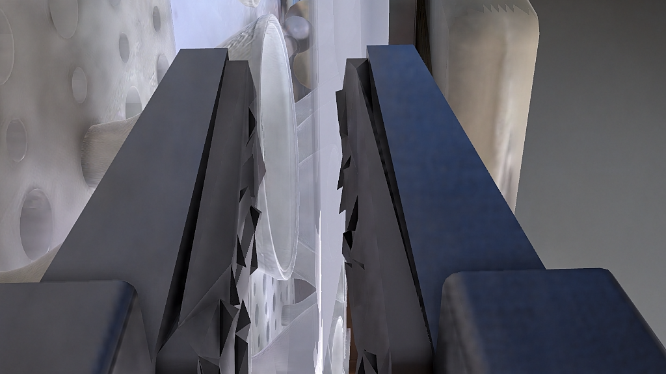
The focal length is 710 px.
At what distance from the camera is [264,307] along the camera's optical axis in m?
0.834

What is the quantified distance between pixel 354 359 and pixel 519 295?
141.9 centimetres

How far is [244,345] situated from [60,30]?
0.955 feet

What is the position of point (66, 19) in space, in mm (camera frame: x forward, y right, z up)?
(307, -116, 73)

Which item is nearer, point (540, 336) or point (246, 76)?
point (540, 336)

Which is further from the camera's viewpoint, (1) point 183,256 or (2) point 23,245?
(2) point 23,245

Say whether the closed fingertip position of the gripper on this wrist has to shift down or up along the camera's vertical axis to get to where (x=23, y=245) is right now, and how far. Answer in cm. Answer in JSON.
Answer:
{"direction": "down", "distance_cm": 2.9}

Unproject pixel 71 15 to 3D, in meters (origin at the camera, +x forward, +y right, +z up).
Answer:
(0.307, -0.114, 0.075)

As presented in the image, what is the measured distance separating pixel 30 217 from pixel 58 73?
0.196 feet

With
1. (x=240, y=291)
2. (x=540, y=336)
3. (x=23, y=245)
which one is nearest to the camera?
(x=540, y=336)

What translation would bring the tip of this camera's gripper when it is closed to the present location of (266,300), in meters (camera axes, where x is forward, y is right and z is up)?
(0.781, -0.077, -0.143)

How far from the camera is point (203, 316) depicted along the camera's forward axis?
3.8 cm

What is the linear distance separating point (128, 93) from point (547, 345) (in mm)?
385

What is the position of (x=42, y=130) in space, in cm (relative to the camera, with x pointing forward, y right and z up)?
(27.4, -11.3, 2.2)

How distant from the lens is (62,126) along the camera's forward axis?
292mm

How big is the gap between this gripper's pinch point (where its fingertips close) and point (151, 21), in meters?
0.365

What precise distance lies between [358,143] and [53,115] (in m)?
0.258

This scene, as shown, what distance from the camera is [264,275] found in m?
0.844

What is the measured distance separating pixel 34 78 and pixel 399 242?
0.852 ft

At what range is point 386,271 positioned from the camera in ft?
0.125

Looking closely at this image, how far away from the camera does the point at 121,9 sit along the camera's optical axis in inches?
14.20

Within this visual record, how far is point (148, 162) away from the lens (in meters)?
0.048

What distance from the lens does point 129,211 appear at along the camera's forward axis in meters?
0.043

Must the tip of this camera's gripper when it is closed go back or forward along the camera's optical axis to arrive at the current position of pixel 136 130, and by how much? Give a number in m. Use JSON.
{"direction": "back", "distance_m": 0.018}

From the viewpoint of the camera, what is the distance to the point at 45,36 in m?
0.277

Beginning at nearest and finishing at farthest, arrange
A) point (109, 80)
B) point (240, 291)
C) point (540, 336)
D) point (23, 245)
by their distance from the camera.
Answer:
point (540, 336), point (240, 291), point (23, 245), point (109, 80)
